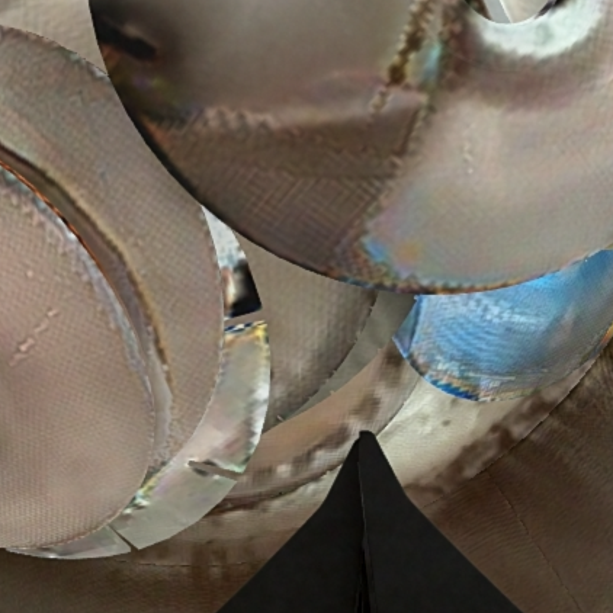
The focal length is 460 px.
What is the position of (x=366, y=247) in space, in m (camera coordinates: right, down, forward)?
(0.009, -0.009, 0.067)

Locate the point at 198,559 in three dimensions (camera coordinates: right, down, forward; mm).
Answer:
(-39, 85, 136)

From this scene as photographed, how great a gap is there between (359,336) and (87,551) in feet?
0.313

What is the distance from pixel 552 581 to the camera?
3.97 inches

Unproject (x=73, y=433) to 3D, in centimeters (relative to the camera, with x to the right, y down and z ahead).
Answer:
(-4.7, 2.5, 8.2)

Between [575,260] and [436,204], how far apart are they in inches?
1.20

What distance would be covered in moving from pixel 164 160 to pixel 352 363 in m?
0.060

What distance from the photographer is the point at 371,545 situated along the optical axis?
5.8 cm

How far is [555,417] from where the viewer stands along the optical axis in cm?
13.7

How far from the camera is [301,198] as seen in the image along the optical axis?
0.061m

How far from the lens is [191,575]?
131 millimetres

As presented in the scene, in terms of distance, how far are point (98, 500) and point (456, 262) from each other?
0.297 ft

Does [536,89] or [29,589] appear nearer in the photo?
[536,89]

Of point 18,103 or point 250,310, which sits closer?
point 18,103

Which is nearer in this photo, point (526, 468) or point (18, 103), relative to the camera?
point (18, 103)

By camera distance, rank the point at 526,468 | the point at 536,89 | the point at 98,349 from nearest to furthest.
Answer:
the point at 536,89 → the point at 98,349 → the point at 526,468

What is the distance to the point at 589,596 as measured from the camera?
0.091 m

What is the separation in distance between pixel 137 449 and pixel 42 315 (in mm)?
33

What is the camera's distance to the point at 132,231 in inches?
2.73

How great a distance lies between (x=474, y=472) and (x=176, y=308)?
0.396 feet

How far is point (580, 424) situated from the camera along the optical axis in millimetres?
128

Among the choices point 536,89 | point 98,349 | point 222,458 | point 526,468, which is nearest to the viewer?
point 536,89

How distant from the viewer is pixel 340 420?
0.111 meters
